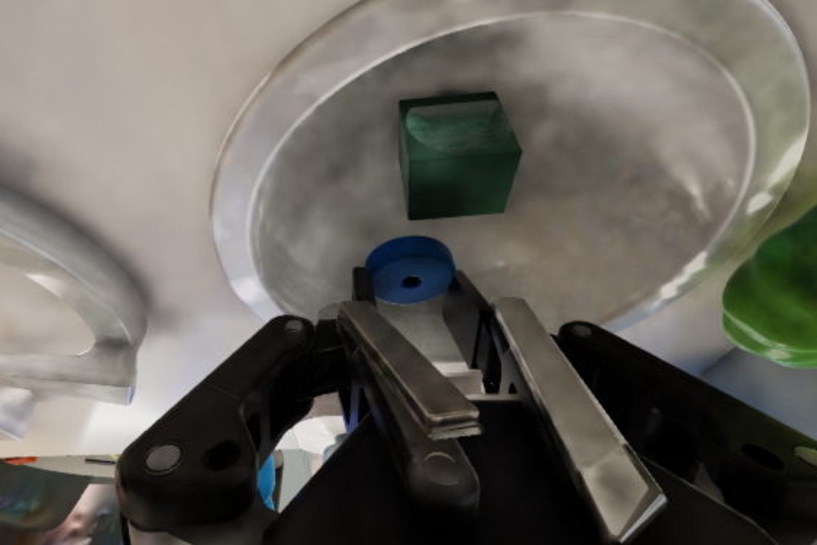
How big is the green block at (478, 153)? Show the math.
Actual span ≈ 4.7 cm
Opposite edges: (398, 160), (522, 150)
Span in the image = √((522 − 398)² + (160 − 150)²) = 124 px
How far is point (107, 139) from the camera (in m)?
0.097
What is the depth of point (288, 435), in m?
0.247
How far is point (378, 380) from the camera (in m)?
0.085
